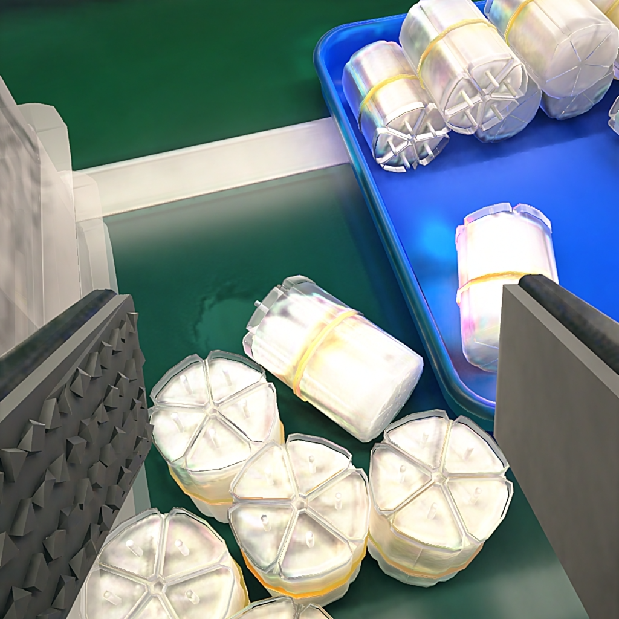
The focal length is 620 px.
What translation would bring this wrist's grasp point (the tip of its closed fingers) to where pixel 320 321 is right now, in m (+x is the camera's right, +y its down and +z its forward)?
(0.003, -0.004, 0.133)

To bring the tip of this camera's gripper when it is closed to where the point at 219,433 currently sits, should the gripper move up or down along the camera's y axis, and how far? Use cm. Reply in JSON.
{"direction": "down", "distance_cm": 2.9}

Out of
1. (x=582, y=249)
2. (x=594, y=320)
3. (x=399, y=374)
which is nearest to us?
(x=594, y=320)

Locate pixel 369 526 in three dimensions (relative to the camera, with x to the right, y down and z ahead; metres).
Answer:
(0.019, 0.069, 0.196)

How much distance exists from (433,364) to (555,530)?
17.8 cm

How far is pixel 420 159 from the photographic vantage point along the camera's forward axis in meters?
0.32

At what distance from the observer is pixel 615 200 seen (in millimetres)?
303

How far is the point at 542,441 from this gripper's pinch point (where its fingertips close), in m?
0.03

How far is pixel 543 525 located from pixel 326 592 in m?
0.12

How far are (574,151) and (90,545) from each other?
32.1 centimetres

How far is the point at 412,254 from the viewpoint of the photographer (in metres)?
0.29

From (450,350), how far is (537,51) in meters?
0.14

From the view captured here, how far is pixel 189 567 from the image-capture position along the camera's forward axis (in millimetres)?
165

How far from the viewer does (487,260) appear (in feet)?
0.79

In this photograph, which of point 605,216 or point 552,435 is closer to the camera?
point 552,435

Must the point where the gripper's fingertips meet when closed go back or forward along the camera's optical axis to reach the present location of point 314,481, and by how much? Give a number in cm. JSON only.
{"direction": "forward", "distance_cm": 8.5}

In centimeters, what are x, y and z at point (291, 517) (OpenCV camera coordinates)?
(-0.5, 5.7, 16.7)

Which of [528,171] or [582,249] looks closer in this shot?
[582,249]

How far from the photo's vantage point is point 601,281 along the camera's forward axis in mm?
276

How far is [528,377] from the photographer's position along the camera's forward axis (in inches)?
3.02

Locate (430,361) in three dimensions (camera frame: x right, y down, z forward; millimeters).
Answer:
(49, 21, 250)

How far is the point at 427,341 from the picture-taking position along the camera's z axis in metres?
0.23

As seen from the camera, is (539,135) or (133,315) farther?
(539,135)

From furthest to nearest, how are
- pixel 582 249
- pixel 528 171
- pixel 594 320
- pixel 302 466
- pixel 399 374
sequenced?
pixel 528 171, pixel 582 249, pixel 399 374, pixel 302 466, pixel 594 320

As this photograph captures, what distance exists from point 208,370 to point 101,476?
0.12 m

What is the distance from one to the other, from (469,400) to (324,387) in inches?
2.02

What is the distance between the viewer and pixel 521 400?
0.08 meters
